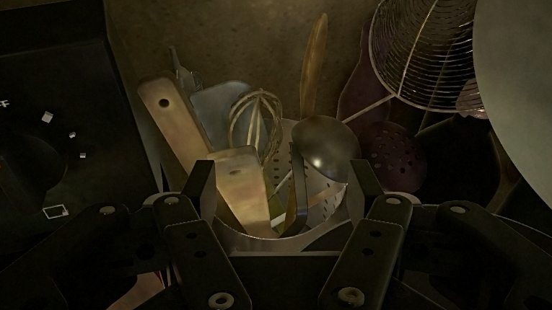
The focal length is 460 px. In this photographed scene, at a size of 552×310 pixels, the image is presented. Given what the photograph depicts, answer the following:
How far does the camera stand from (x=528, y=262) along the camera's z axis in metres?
0.11

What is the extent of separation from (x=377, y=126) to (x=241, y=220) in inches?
5.25

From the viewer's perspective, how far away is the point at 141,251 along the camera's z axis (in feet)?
0.46

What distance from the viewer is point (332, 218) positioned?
35.0cm

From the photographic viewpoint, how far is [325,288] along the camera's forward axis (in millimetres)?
93

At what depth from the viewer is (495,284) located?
0.385 ft

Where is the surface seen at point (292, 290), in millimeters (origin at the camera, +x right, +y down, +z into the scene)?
(4, 31, 102)

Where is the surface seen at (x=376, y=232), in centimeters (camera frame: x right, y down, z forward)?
(2.5, 2.0, 11.5)

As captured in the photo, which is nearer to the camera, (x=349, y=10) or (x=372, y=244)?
(x=372, y=244)

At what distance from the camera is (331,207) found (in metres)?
0.45

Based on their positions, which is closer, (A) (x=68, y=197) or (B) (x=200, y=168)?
(B) (x=200, y=168)

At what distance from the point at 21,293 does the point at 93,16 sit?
19.7 centimetres

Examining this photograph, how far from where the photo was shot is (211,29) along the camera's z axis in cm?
38.9

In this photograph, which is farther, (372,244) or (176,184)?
(176,184)

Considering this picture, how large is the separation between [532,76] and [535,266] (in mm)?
153

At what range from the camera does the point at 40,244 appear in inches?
4.66

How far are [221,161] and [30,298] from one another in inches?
5.30
